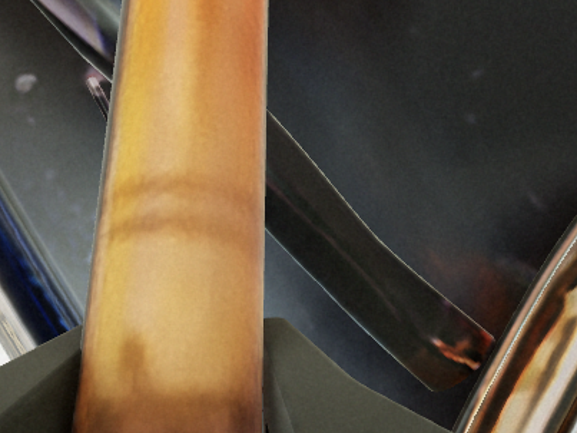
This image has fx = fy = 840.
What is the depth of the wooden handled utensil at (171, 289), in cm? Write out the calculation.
True size ≈ 1.9 cm
Edges: (87, 288), (263, 291)
Size in pixels = √((263 - 87)² + (291 - 288)²) = 176 px
Depth = focal length · true size / size in pixels = 840 · 1.9 / 176 = 9.1 cm
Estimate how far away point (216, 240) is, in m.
0.090
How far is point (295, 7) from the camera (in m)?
0.332
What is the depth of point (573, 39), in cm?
32.9
